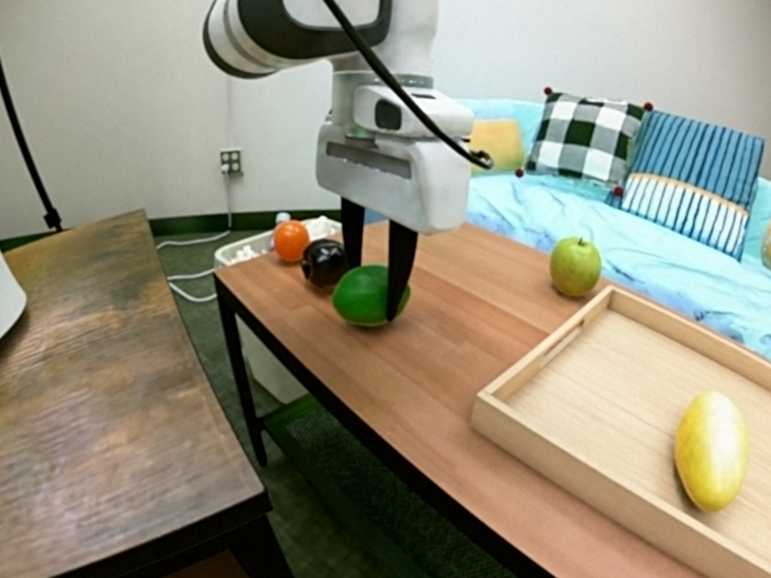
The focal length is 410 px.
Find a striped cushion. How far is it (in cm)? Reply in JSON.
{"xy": [690, 195], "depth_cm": 93.7}
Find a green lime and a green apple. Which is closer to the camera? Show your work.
Green lime: pixel (357, 296), depth ≈ 38.6 cm
Green apple: pixel (572, 254), depth ≈ 48.7 cm
Depths: 38.6 < 48.7
Closer: green lime
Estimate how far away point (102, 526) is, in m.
0.118
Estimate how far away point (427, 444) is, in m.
0.304
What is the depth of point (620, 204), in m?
1.112
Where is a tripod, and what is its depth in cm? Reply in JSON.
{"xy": [54, 217], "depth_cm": 79.1}
